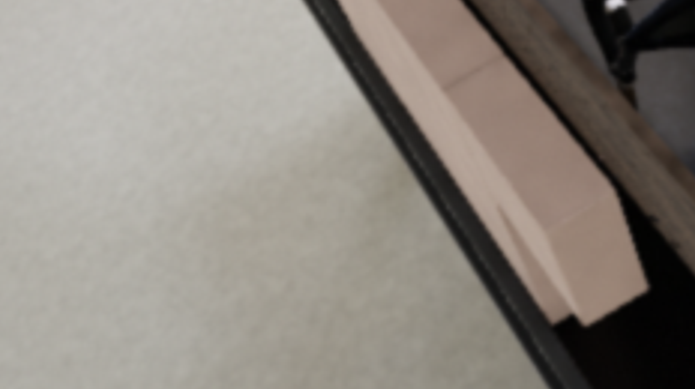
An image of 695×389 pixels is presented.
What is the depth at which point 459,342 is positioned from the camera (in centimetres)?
194.6

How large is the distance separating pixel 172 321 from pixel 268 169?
37.3 centimetres

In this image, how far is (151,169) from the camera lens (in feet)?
8.28

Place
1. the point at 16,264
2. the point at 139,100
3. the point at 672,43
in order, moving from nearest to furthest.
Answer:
1. the point at 672,43
2. the point at 16,264
3. the point at 139,100

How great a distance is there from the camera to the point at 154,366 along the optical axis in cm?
217.5

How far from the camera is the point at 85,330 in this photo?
7.547 feet

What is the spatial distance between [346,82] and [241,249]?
0.44m

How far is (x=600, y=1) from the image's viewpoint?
0.85 metres

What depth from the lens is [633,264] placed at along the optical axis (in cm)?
73.1

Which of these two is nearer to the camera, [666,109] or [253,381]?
[666,109]

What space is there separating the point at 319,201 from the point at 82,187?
604mm

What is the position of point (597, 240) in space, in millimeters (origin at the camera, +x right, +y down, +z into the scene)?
(153, 28, 702)

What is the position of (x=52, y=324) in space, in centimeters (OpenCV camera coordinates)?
(-58.3, 25.8, 234.6)

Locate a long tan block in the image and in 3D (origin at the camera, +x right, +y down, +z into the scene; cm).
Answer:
[534,204], at (11.2, 0.6, 69.3)

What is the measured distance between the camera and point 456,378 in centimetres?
190.5

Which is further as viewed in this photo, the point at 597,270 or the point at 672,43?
the point at 672,43

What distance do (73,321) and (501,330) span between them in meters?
0.89

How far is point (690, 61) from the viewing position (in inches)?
44.44
